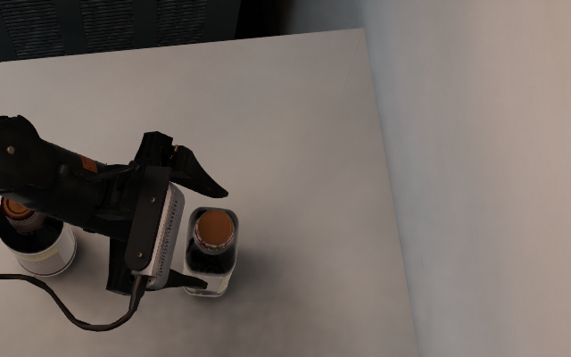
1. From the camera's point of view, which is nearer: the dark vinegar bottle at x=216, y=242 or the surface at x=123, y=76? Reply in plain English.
The dark vinegar bottle at x=216, y=242 sits closer.
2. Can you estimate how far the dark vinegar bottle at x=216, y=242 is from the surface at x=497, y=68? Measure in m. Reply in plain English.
About 0.29 m, straight-line.
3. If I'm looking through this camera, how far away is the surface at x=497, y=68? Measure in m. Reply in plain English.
Maybe 0.89 m.
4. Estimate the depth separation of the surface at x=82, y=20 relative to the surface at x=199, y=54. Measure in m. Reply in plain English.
It's 0.35 m farther away.
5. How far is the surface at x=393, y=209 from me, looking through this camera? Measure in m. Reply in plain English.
Estimated at 1.30 m.
